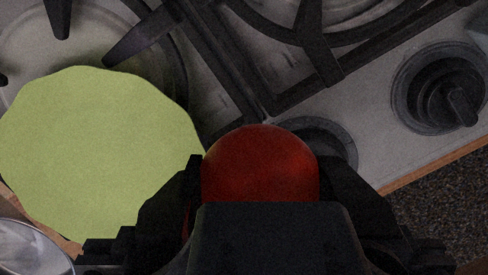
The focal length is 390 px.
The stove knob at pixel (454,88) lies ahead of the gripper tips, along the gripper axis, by 0.043 m.
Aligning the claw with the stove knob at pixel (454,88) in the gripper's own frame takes 0.088 m to the right and 0.022 m up.
